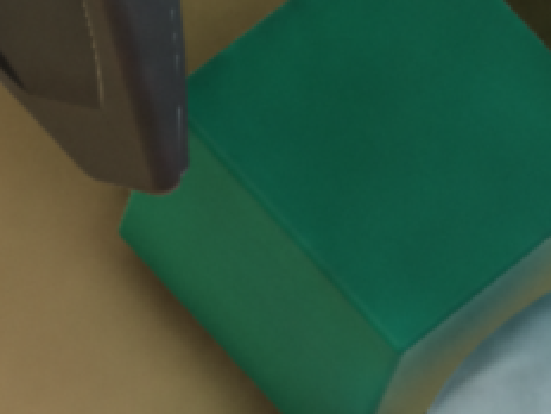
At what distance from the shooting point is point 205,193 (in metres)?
0.56

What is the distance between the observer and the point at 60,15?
49.9 centimetres

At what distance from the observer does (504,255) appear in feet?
1.80

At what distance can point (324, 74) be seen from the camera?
1.812ft

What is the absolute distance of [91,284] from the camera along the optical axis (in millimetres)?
574

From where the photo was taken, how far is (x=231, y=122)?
0.55 m

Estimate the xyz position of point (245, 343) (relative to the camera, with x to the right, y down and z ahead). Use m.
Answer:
(-0.003, 0.012, 0.567)

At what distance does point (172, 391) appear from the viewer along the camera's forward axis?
57.2cm

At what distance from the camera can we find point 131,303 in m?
0.57

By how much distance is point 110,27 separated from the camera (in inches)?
19.22
